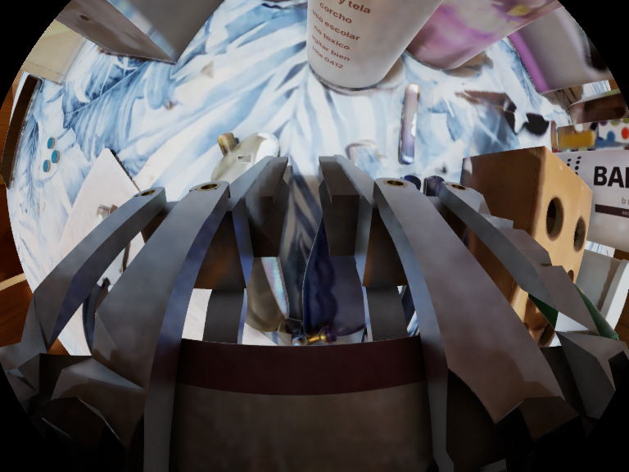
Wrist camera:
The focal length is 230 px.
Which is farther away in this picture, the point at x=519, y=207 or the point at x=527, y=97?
The point at x=527, y=97.
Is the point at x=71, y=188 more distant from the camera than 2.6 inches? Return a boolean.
True
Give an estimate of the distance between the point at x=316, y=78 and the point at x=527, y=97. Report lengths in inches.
Around 8.6 inches.
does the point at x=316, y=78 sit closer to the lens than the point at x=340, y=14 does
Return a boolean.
False
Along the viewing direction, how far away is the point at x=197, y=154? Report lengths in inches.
Around 5.4 inches.
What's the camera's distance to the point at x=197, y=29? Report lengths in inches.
Around 4.5 inches.
